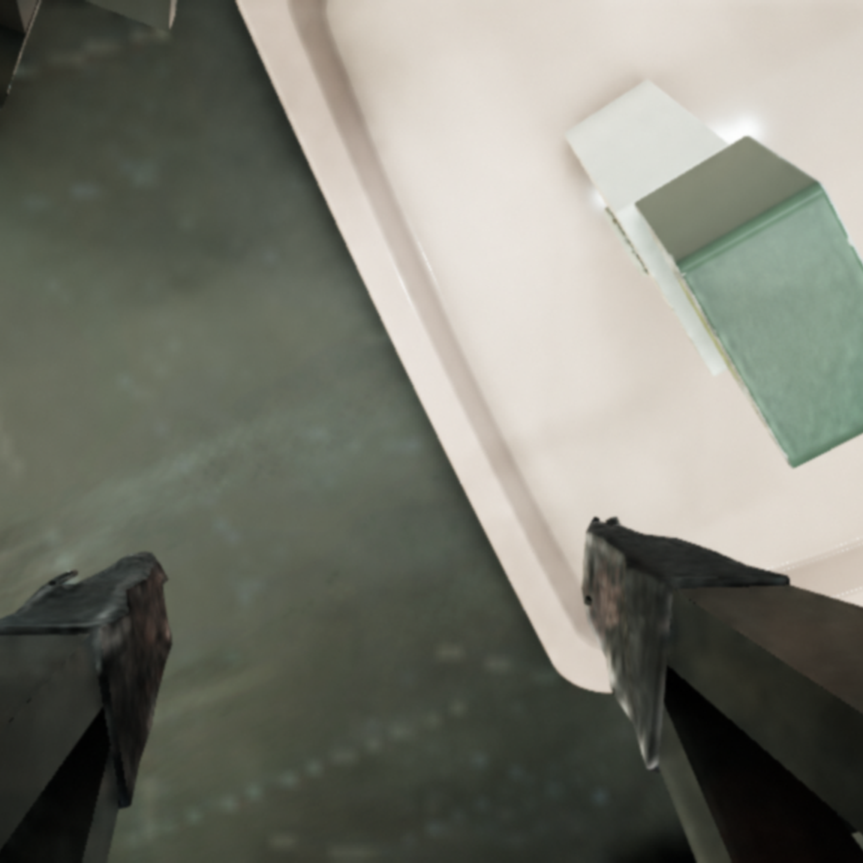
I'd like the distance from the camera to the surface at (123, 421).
30.0 centimetres.

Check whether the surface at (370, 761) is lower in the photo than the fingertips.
Yes.

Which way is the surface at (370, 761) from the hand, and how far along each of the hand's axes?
Right 1.1 centimetres, down 16.7 centimetres, forward 13.3 centimetres.

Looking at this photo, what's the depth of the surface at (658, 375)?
28.0 centimetres.

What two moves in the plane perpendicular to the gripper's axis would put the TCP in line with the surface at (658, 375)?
Right 7.7 centimetres, down 3.8 centimetres.

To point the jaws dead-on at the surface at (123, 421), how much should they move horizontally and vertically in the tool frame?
Left 5.5 centimetres, down 5.8 centimetres.

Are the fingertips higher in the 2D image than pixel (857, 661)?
Yes.

